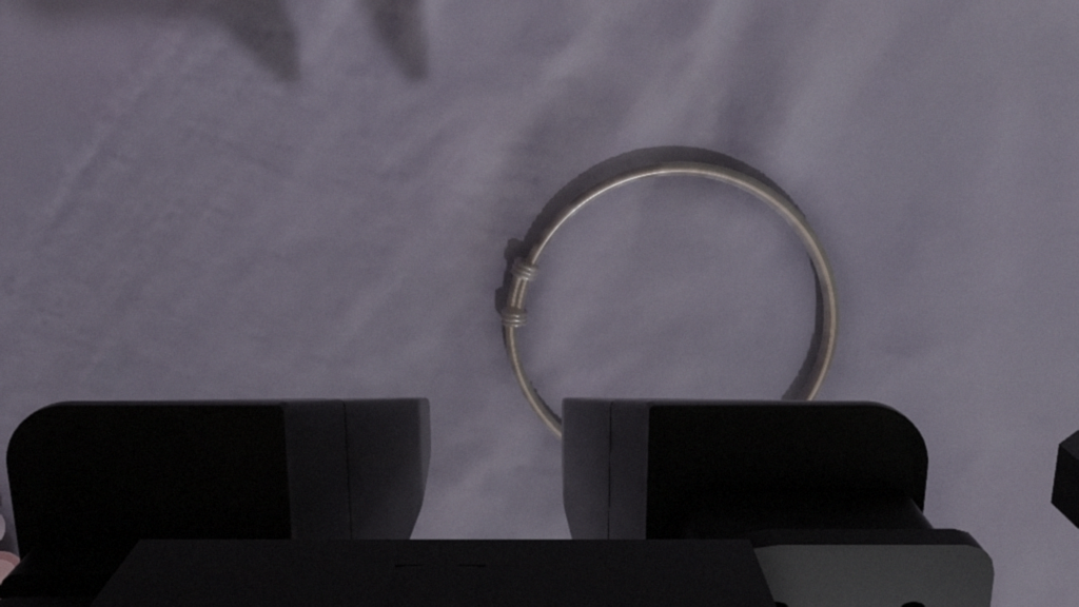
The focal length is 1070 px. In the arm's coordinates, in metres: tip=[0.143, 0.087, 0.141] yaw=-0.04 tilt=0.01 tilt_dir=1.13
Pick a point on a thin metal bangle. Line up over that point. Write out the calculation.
Thin metal bangle: at (826, 356)
Spot straight below the gripper: (504, 326)
Gap right in the image ~ 0.071 m
Gap up in the image ~ -0.006 m
Image right, in the arm's axes = (cos(yaw), sin(yaw)) = (cos(-0.04), sin(-0.04)) = (0.999, -0.040)
Image up, in the arm's axes = (-sin(yaw), cos(yaw)) = (0.040, 0.999)
Move = gap right * image right + gap up * image up = 0.071 * (0.999, -0.040) + (-0.006) * (0.040, 0.999) = (0.071, -0.009) m
Target = tip + move = (0.143, 0.087) + (0.071, -0.009) = (0.214, 0.078) m
Distance to move = sqrt(0.071**2 + (-0.009)**2) = 0.072 m
Lined up before moving (within 0.02 m)? 0.072 >= 0.02, so no
